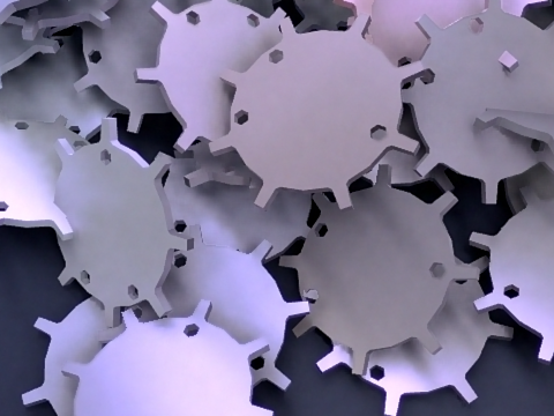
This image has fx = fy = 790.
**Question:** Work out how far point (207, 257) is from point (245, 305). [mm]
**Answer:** roughly 14 millimetres

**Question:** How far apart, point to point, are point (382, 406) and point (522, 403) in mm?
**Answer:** roughly 28 millimetres

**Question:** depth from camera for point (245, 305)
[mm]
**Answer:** roughly 166 millimetres

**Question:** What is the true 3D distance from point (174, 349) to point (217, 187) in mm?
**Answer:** roughly 43 millimetres

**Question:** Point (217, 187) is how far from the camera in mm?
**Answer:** roughly 184 millimetres

